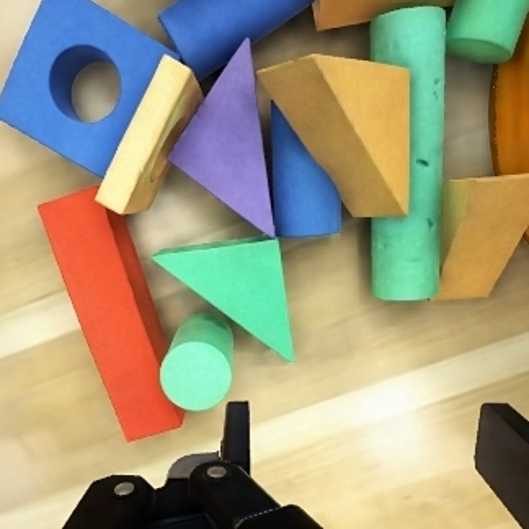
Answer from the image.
Measured from the fingertips, the red long block at (116, 268) is 19.1 cm away.
From the current fingertip position, the surface at (471, 467) is reached by moving 12.3 cm right, 12.5 cm down and 19.2 cm forward.
Looking at the orange triangle block at (333, 108) and the green block at (404, 43), the one closer to the robot's fingers is the orange triangle block.
In the gripper's forward direction, the gap from the tips to the green cylinder block at (206, 340) measures 12.7 cm.
The approach depth from the fingertips to the pale flat block at (157, 126) is about 12.2 cm.
The side of the gripper that the pale flat block at (157, 126) is on is the left.
The arm's lateral step to align the jaws with the green cylinder block at (206, 340) is 5.5 cm left.
Seen from the gripper's frame, the fingertips reach the surface at (436, 461) by moving 9.9 cm right, 12.0 cm down and 19.2 cm forward.
